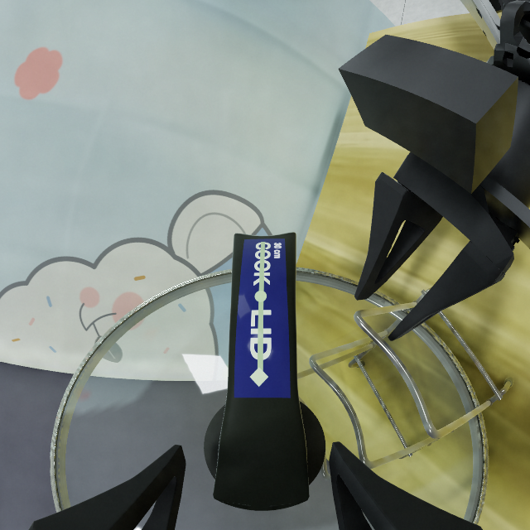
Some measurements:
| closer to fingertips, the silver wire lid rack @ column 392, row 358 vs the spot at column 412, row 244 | silver wire lid rack @ column 392, row 358 |
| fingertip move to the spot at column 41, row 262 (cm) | 25.5 to the left / 5.9 up / 15.7 forward |
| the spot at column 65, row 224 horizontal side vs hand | left |
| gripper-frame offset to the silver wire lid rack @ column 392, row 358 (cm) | 7.0 to the right / 2.9 up / 3.3 forward |
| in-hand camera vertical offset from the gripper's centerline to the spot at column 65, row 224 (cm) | 10.1 up |
